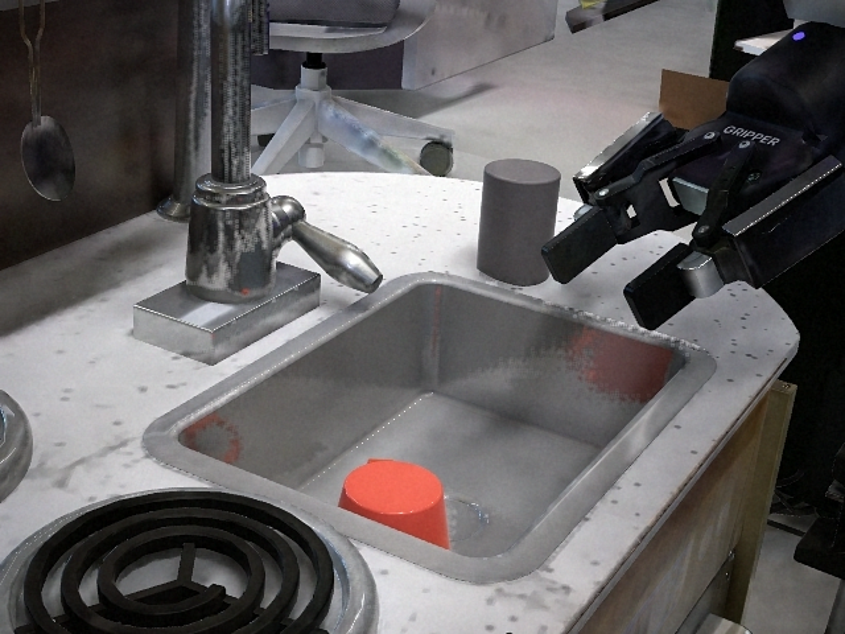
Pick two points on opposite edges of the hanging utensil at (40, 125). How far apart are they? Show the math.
Real span: about 9.6 cm
Edges: (18, 4), (55, 200)
Span in pixels = sqrt((55 - 18)^2 + (200 - 4)^2) = 199 px
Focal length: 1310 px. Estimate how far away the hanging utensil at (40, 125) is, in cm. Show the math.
Distance = focal length * real span / span in pixels = 1310 * 9.6 / 199 = 63.2 cm
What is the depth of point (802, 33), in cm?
61.7
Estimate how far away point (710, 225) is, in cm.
57.4
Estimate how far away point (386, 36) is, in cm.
224.3
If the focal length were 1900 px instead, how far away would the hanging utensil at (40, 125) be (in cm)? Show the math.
Distance = focal length * real span / span in pixels = 1900 * 9.6 / 199 = 91.7 cm
